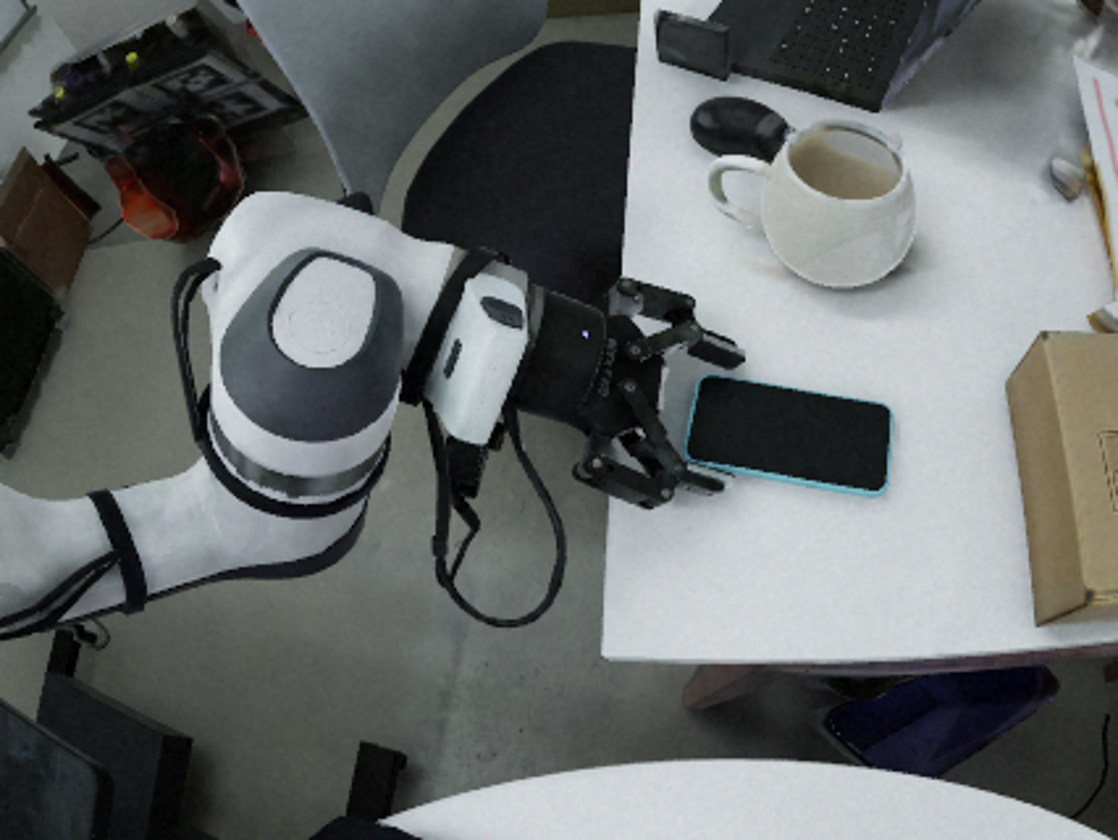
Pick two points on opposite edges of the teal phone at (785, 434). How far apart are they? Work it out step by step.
Real size: about 14.1 cm
Edge pixels: (690, 418), (891, 453)
Size in pixels = sqrt((891 - 690)^2 + (453 - 418)^2) = 204 px
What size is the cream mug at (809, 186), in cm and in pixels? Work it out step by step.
Real size: about 11.8 cm
Edge pixels: (797, 128), (831, 285)
Size in pixels = sqrt((831 - 797)^2 + (285 - 128)^2) = 161 px
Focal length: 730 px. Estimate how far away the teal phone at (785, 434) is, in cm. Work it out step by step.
Distance = focal length * real size / size in pixels = 730 * 14.1 / 204 = 50.5 cm
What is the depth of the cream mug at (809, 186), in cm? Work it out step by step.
Distance = focal length * real size / size in pixels = 730 * 11.8 / 161 = 53.5 cm
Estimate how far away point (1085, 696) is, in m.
1.04
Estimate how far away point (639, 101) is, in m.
0.67
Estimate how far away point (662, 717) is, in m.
1.10
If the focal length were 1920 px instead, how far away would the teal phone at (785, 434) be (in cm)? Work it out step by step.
Distance = focal length * real size / size in pixels = 1920 * 14.1 / 204 = 132.7 cm
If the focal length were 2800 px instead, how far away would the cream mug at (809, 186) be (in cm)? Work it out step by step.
Distance = focal length * real size / size in pixels = 2800 * 11.8 / 161 = 205.2 cm
